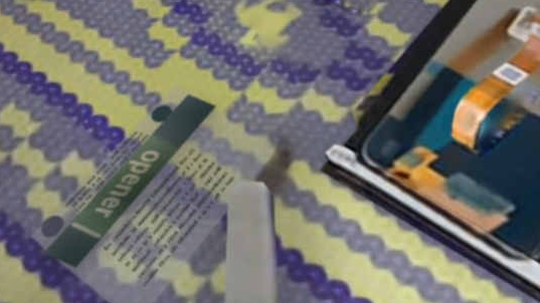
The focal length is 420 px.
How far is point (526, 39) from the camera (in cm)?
18.1
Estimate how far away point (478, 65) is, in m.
0.177
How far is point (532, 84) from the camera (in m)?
0.173
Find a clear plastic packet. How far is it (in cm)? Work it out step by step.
Pixel: (146, 212)
Endpoints: (83, 280), (219, 112)
Size in pixels = sqrt((219 - 83)^2 + (280 - 112)^2) = 216 px
True size: about 8.6 cm
Depth = focal length * true size / size in pixels = 420 * 8.6 / 216 = 16.7 cm
